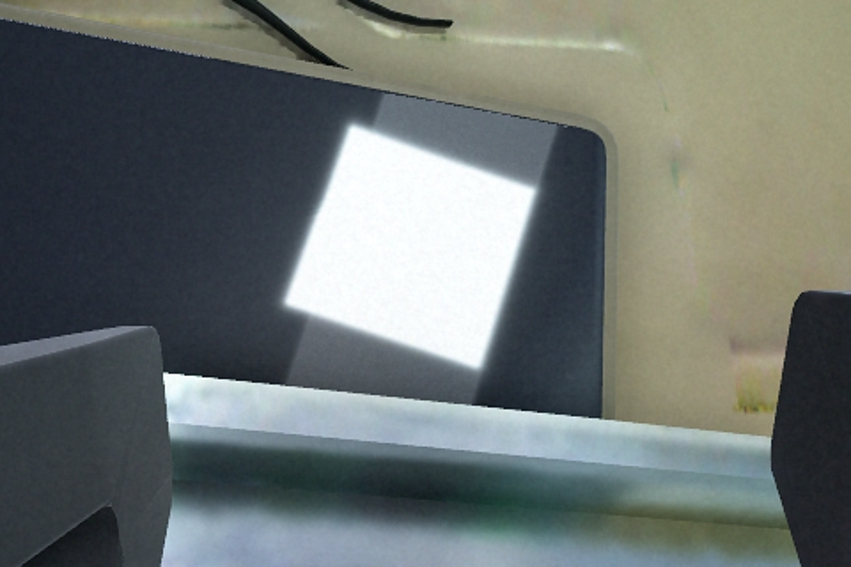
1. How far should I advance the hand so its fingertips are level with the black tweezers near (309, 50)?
approximately 13.4cm
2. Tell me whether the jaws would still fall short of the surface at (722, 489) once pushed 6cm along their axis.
yes
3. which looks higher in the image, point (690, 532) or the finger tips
the finger tips
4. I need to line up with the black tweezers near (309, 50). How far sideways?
left 2.2cm
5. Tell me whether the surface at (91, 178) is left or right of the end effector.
left
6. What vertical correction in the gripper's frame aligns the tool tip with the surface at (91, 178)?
down 1.6cm
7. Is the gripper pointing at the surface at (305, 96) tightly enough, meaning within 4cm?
yes
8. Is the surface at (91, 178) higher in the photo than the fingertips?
yes
